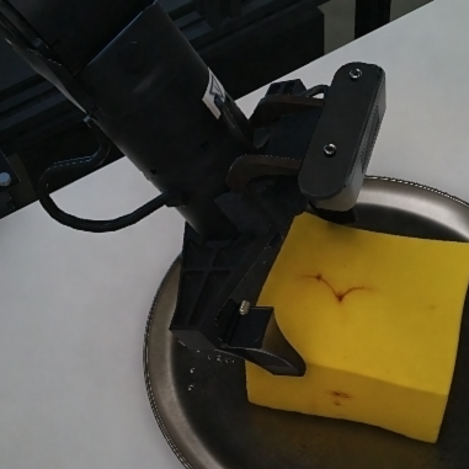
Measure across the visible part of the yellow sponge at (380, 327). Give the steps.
Real span ~ 11.7 cm
Edge pixels: (257, 302), (457, 344)
Span in the image = sqrt((457 - 257)**2 + (344 - 302)**2) = 204 px
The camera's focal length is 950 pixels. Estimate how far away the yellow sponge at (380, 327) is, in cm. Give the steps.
Distance = focal length * real span / span in the image = 950 * 11.7 / 204 = 54.5 cm
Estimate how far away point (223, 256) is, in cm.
48.5
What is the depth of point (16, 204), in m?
1.348
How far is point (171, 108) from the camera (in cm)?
42.3
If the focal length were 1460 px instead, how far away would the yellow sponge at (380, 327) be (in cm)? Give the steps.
Distance = focal length * real span / span in the image = 1460 * 11.7 / 204 = 83.7 cm
